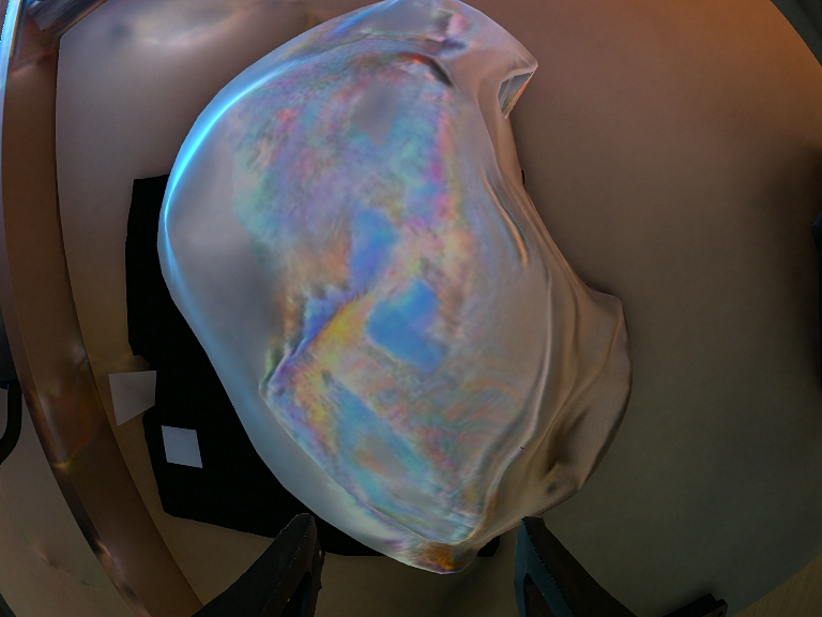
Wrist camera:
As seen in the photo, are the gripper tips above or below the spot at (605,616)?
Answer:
above
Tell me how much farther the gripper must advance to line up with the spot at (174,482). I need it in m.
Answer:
approximately 0.154 metres
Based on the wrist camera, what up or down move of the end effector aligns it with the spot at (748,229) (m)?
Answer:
0.049 metres up
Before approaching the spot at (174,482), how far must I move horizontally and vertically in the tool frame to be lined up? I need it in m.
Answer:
0.218 metres left; 0.175 metres down
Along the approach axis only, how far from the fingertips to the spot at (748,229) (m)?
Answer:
approximately 0.213 metres
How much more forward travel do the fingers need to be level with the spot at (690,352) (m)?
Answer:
approximately 0.184 metres
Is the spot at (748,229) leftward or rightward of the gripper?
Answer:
right
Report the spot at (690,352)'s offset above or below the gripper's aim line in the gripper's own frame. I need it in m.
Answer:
0.053 metres down
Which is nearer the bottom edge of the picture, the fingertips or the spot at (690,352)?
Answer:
the fingertips
